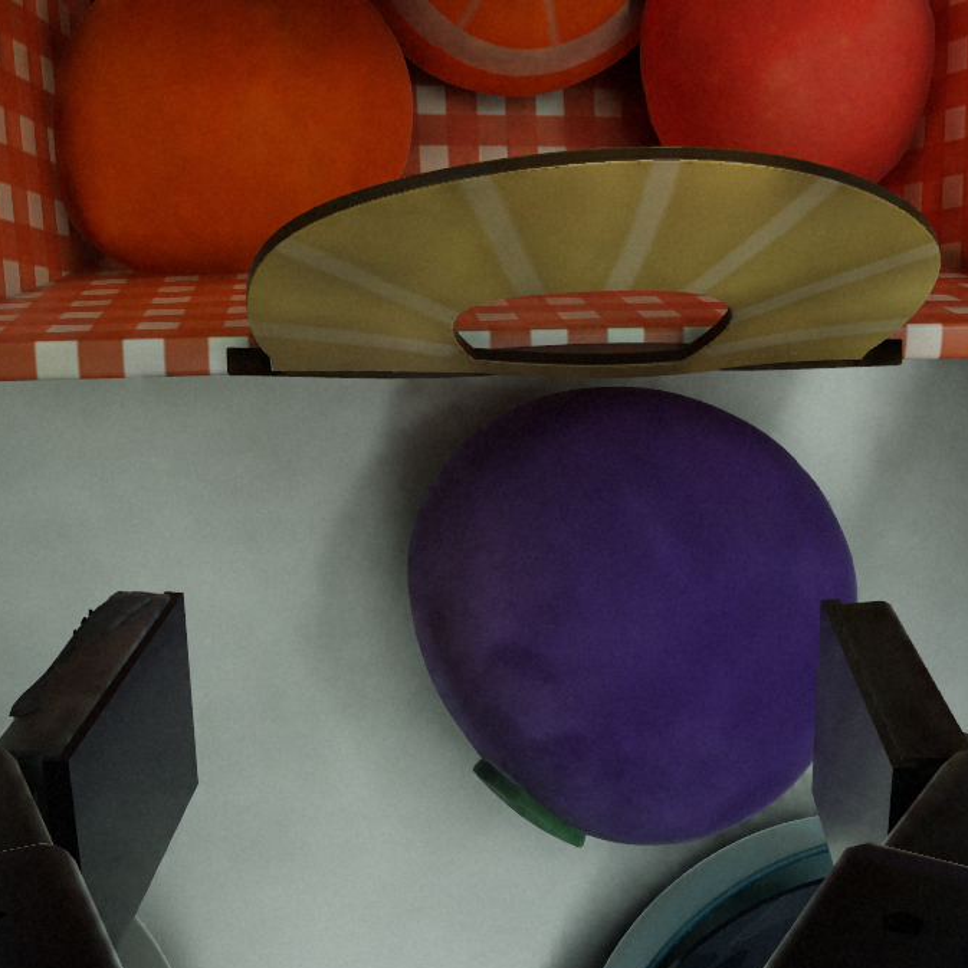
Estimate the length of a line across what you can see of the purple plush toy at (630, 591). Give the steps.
Actual size ≈ 7.6 cm
Edges: (541, 397), (737, 824)
Size in the image = √((737 − 541)² + (824 − 397)²) = 470 px
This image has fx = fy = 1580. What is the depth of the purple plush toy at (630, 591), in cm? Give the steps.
Distance = focal length × actual size ÷ size in the image = 1580 × 7.6 ÷ 470 = 25.5 cm
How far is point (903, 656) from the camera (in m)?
0.14
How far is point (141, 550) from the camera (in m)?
0.29
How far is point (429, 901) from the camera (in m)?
0.30
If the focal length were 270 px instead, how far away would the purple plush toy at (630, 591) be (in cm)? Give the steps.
Distance = focal length × actual size ÷ size in the image = 270 × 7.6 ÷ 470 = 4.4 cm
